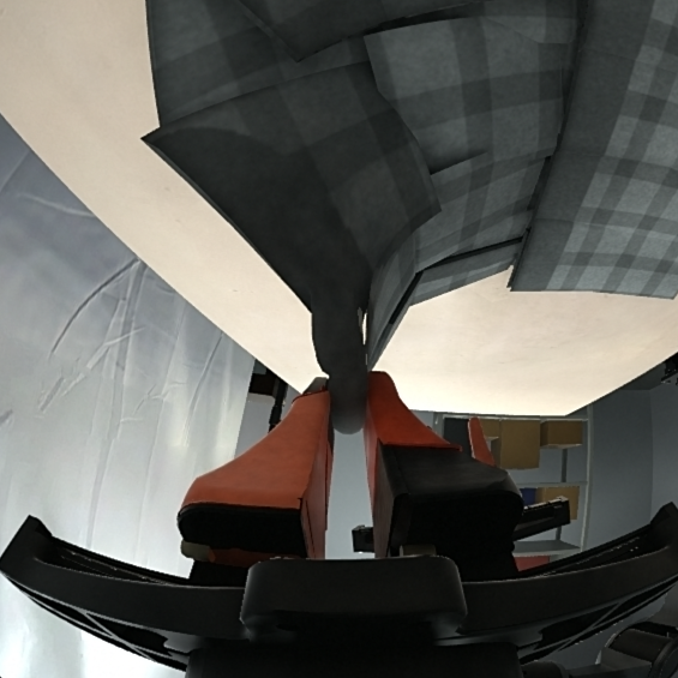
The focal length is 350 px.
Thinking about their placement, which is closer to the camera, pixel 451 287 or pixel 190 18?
pixel 190 18

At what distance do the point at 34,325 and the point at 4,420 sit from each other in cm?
11.5

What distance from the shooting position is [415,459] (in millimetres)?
68

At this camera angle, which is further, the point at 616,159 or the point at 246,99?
the point at 616,159

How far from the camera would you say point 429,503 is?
50mm

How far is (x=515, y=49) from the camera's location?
8.6cm

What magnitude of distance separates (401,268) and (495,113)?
0.080m

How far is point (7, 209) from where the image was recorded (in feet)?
0.753

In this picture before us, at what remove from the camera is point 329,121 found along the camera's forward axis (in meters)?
0.094

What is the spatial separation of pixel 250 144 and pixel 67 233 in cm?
39.3

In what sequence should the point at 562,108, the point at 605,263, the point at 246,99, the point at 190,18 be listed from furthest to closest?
the point at 605,263
the point at 562,108
the point at 246,99
the point at 190,18

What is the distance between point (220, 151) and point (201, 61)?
28 mm

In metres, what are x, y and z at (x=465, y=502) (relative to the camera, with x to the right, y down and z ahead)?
(0.021, 0.027, 0.050)

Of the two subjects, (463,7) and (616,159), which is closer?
(463,7)

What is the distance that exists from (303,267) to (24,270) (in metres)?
0.383

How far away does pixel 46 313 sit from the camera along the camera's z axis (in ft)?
0.993

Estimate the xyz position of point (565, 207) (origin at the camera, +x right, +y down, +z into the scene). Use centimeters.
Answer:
(13.1, -7.4, 15.8)

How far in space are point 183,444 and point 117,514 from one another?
19.4cm

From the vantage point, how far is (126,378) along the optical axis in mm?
445

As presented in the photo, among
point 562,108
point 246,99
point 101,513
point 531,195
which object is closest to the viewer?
point 246,99

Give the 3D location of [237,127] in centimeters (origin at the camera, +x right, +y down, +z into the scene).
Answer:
(-2.9, -5.9, 8.1)

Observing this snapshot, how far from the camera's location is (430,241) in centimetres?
16.2

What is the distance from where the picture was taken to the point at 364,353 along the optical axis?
0.335 feet
